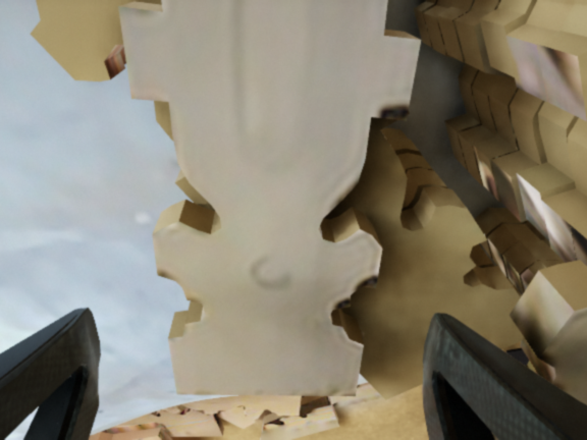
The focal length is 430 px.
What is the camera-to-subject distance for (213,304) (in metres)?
0.129

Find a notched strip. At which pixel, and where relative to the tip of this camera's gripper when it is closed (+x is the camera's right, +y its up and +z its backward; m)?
(508, 135), offset (0.080, 0.054, -0.052)

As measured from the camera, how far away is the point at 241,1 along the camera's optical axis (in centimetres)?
8.5

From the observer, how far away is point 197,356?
0.141 metres

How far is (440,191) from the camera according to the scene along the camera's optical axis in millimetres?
137

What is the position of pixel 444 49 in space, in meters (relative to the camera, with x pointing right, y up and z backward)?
(0.049, 0.055, -0.142)

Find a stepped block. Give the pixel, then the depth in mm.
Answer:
(543, 186), 124 mm

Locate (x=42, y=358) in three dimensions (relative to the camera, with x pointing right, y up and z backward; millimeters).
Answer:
(-43, -24, -72)

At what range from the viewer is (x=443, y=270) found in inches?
5.63

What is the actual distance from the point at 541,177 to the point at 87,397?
131 mm

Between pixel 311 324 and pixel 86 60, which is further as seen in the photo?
pixel 311 324

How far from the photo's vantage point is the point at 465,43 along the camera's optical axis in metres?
0.124

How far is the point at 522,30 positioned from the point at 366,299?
3.52 inches

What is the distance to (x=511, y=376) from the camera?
0.072 meters

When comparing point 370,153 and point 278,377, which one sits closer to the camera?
point 370,153

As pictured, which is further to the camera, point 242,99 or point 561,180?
point 561,180

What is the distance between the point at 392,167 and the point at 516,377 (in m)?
0.065

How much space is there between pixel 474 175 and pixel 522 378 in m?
0.116

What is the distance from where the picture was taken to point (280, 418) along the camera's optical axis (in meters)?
0.586
